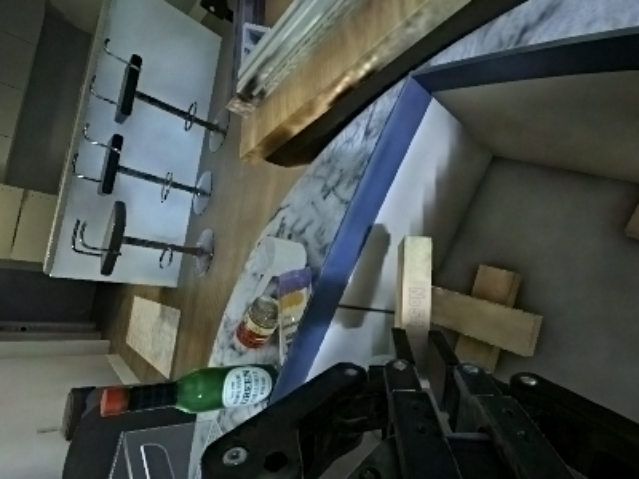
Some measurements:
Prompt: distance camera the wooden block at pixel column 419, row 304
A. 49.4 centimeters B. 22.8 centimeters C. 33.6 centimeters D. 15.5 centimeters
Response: D

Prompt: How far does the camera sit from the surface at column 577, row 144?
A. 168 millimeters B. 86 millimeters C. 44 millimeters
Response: A

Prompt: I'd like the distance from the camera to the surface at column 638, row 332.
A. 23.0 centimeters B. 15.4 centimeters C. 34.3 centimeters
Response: B

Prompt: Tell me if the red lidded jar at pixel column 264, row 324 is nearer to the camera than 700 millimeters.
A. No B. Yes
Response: B

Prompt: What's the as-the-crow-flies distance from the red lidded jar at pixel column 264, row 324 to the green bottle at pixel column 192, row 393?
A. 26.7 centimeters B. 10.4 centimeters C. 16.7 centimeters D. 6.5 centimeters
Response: B

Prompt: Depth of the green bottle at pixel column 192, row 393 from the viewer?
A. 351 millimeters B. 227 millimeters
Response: A

